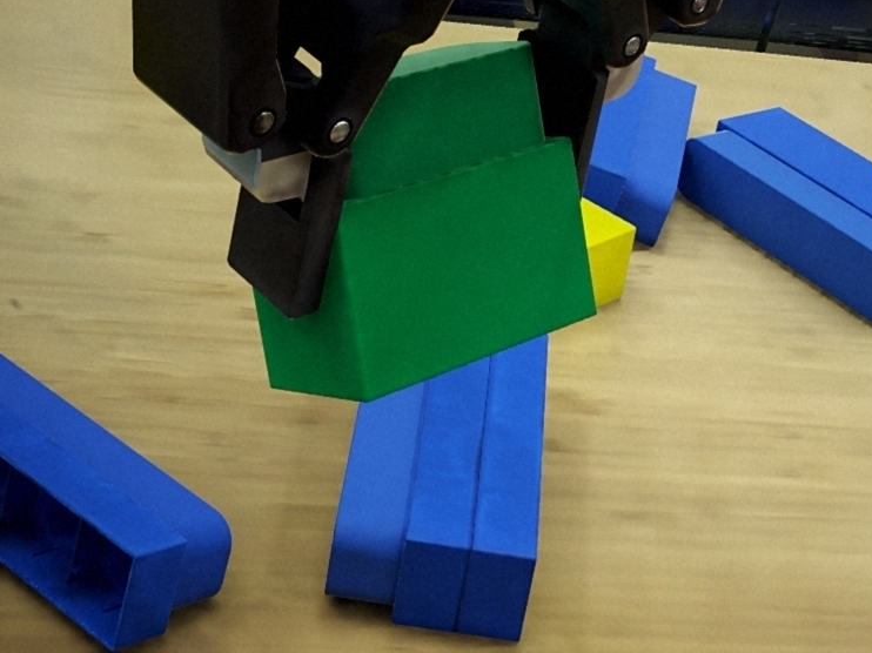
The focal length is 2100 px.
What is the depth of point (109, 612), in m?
0.589
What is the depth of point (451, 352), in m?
0.409
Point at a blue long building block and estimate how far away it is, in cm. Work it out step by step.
Location: (485, 612)
Edges: (478, 481), (540, 488)
Apparent span = √((540 − 478)² + (488 − 481)²) = 62 px
True span ≈ 1.9 cm
Distance = focal length × true span / apparent span = 2100 × 1.9 / 62 = 64.4 cm
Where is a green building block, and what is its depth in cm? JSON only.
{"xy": [463, 228], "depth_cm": 41.0}
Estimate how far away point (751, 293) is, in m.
0.830
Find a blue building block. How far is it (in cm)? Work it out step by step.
Location: (423, 558)
Edges: (413, 485), (476, 495)
Apparent span = √((476 − 413)² + (495 − 485)²) = 64 px
True span ≈ 1.9 cm
Distance = focal length × true span / apparent span = 2100 × 1.9 / 64 = 62.3 cm
